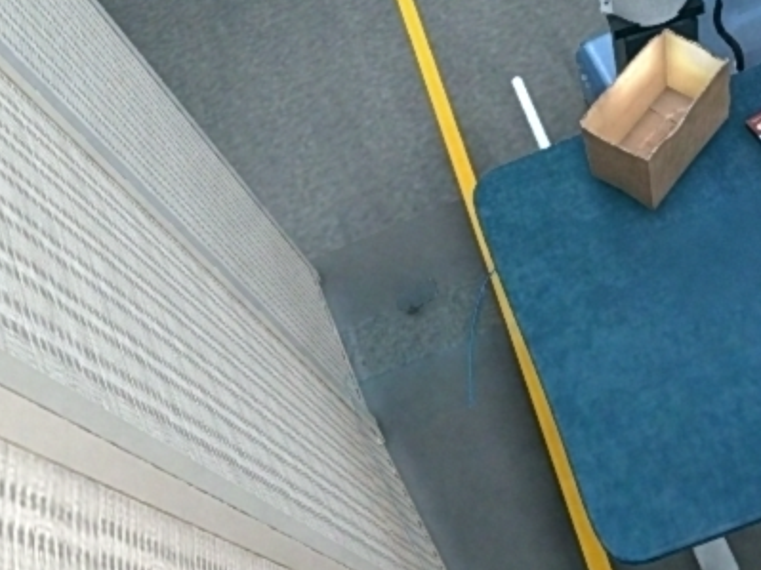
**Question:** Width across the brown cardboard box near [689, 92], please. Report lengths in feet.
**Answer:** roughly 0.9 feet

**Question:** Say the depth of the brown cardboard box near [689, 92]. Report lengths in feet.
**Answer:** 5.2 feet or so.

